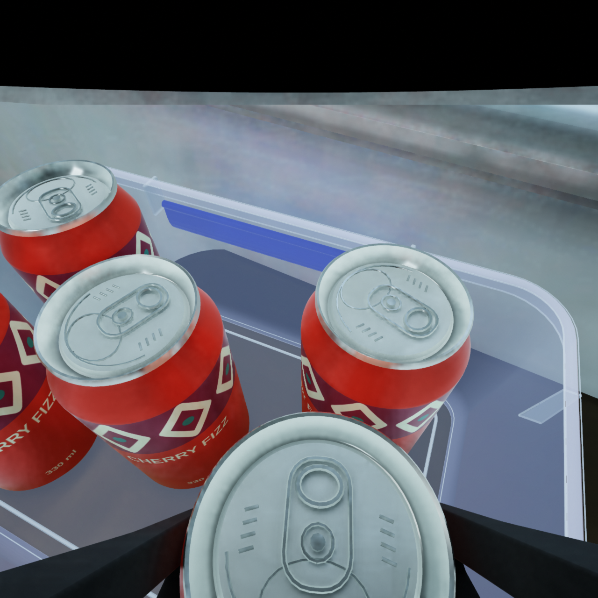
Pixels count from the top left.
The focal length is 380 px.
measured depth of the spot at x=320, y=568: 7.8 cm.
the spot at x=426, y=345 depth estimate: 12.5 cm.
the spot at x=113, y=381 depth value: 11.4 cm.
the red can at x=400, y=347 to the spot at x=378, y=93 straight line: 11.5 cm.
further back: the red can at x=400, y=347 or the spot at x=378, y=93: The red can at x=400, y=347.
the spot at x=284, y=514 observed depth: 8.3 cm.
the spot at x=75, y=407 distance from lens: 12.4 cm.
